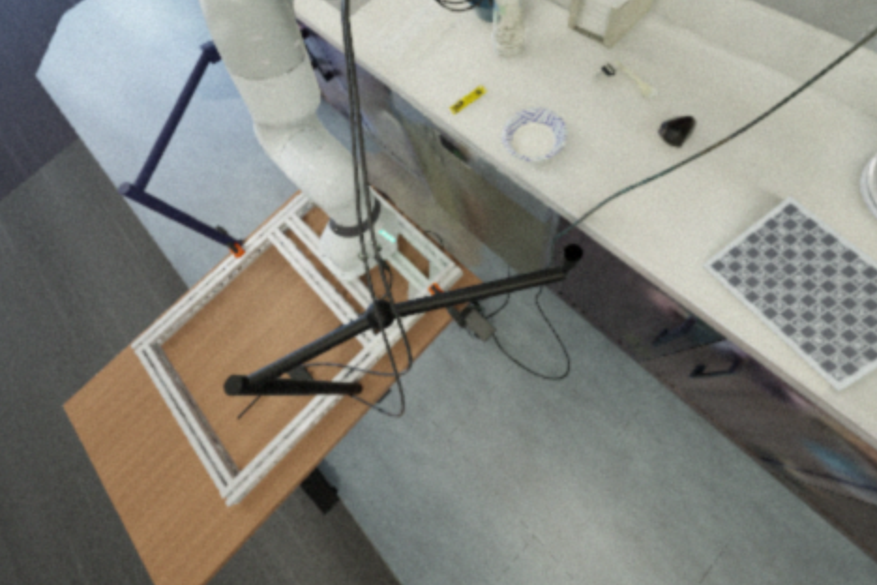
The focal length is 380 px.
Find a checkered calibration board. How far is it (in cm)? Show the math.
Pixel: (816, 295)
Edges: (781, 340), (863, 252)
Size in the image = √((863 - 781)² + (340 - 252)²) = 120 px
True size ≈ 20.6 cm
Depth = focal length · true size / size in the image = 380 · 20.6 / 120 = 65.2 cm
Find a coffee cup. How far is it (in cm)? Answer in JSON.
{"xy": [505, 32], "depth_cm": 95.9}
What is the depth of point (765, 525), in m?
1.301
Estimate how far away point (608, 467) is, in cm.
142.3
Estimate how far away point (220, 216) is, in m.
2.066
